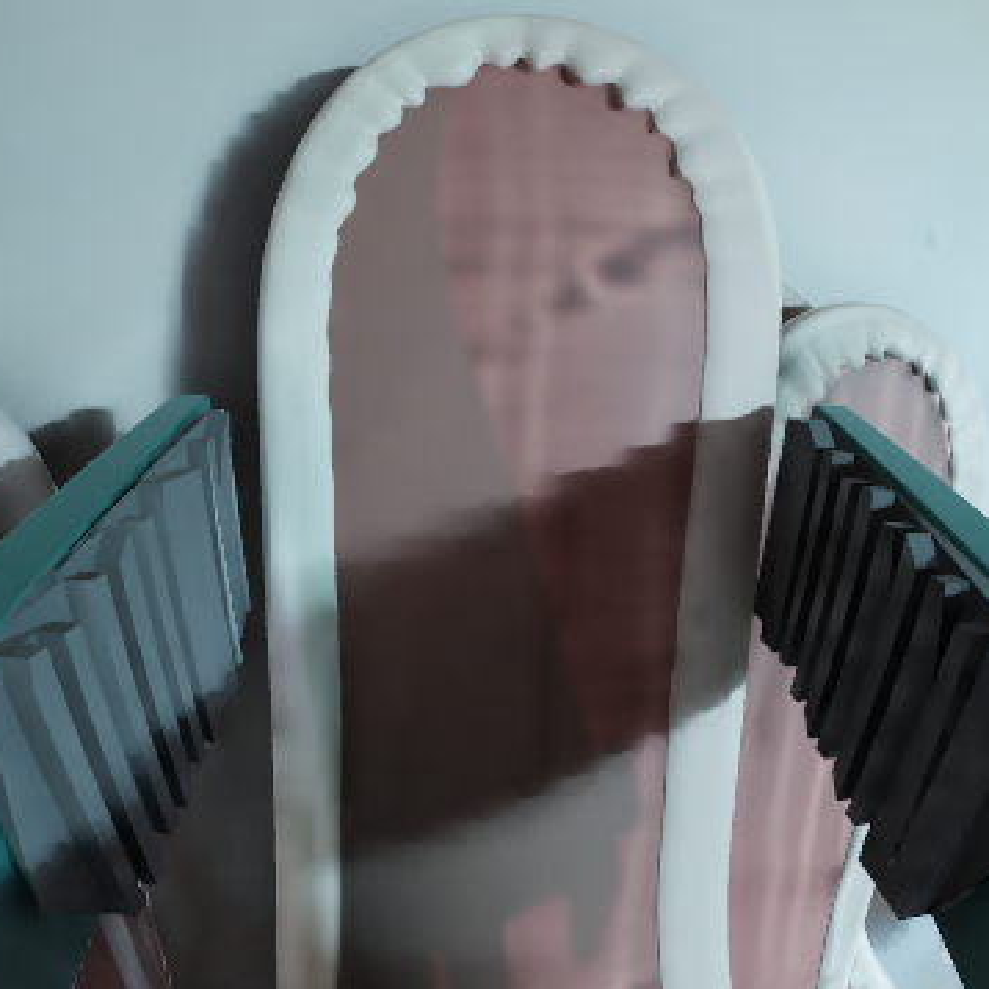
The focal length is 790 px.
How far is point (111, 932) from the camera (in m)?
0.082
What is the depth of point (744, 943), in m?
0.111
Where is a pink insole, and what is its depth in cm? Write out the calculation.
Location: (484, 901)
Edges: (268, 627), (753, 618)
Size in the image = √((753 − 268)² + (627 − 618)²) = 485 px
Actual size ≈ 5.2 cm
Distance = focal length × actual size ÷ size in the image = 790 × 5.2 ÷ 485 = 8.5 cm
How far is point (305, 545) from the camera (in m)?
0.080
